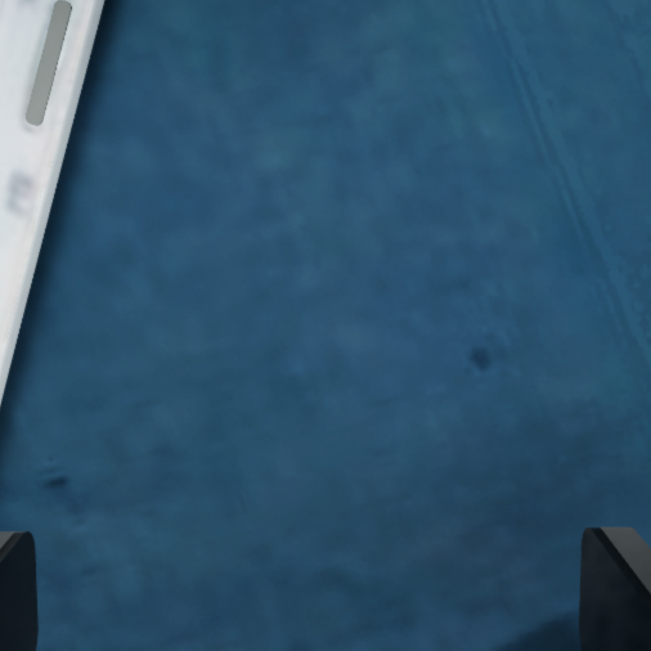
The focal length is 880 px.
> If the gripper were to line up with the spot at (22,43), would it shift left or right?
Left!
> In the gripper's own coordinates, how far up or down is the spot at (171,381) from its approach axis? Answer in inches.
Shift 0.6 inches down.
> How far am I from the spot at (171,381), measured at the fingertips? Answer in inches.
Looks like 7.6 inches.
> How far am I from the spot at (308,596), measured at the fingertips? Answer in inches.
8.2 inches in a straight line.
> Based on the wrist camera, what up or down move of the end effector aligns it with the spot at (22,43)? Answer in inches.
The spot at (22,43) is 4.2 inches up.
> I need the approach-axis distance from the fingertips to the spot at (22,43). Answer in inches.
6.7 inches in the pointing direction.
